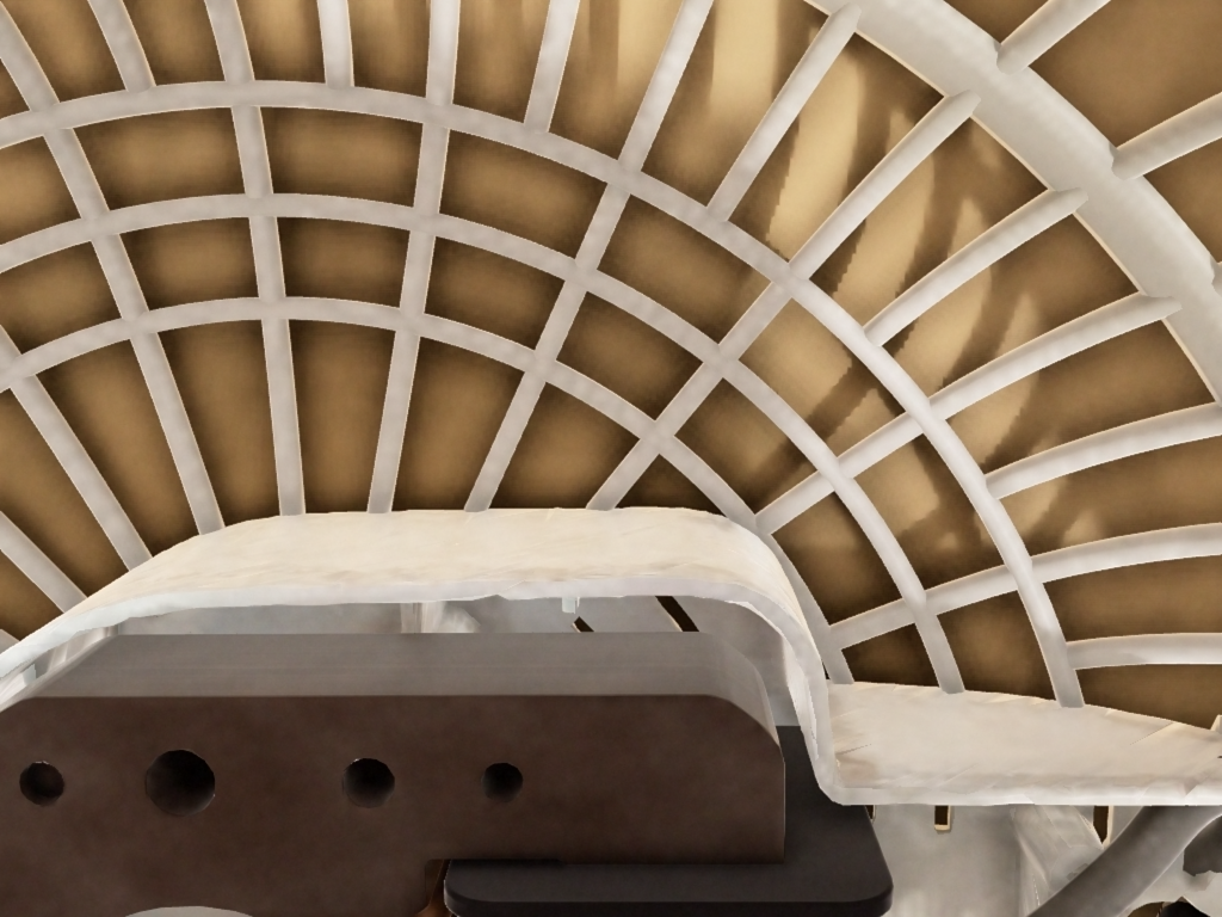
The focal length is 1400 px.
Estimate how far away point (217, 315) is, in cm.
12.4
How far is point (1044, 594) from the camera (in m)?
0.119
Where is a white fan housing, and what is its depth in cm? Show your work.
Location: (1048, 859)
Opposite edges: (57, 458), (1115, 458)
Apparent span = 1115 - 57 = 1058 px
Real span ≈ 9.4 cm
Distance = focal length * real span / apparent span = 1400 * 9.4 / 1058 = 12.4 cm
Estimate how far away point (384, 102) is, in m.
0.114
